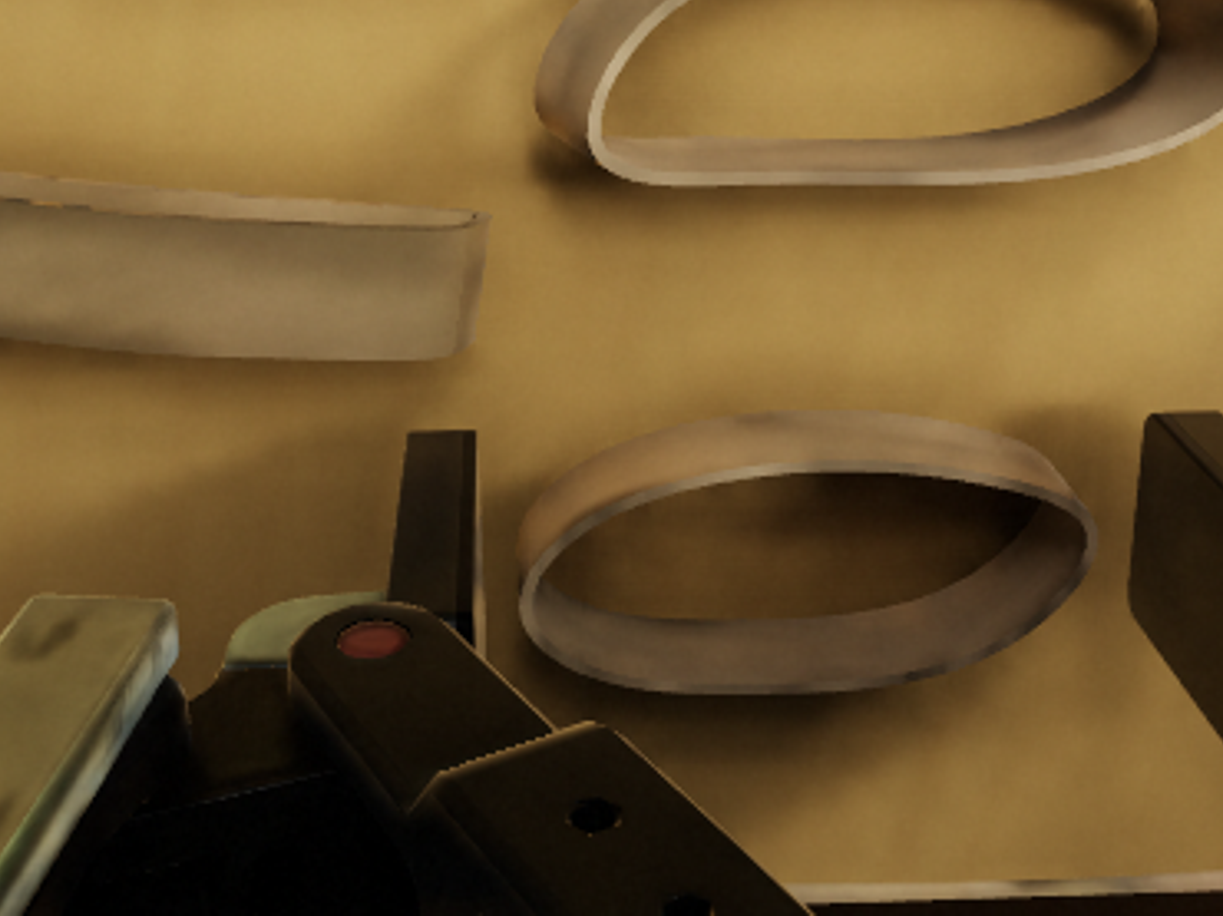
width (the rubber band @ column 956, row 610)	28 millimetres.
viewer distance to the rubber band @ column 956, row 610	173 millimetres.
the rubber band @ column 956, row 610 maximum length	56 millimetres.
